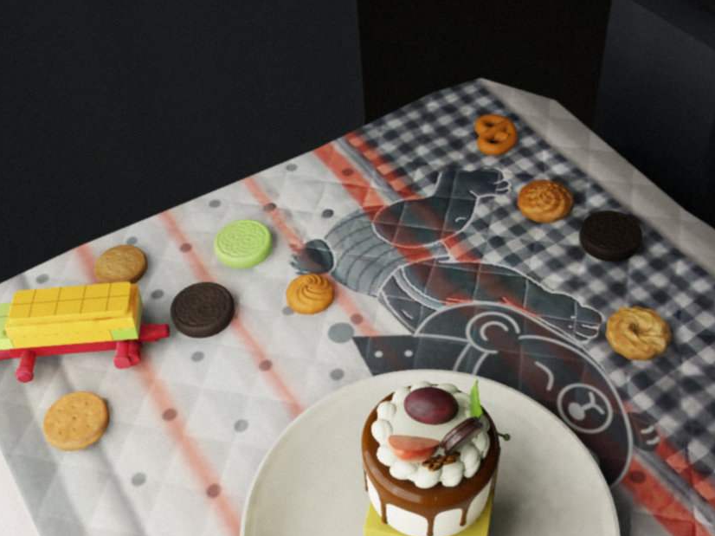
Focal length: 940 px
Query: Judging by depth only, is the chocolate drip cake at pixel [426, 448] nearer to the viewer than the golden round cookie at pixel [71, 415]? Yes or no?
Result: yes
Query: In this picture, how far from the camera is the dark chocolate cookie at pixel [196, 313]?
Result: 620 millimetres
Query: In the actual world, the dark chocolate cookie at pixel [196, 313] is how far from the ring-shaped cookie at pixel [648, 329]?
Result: 290 millimetres
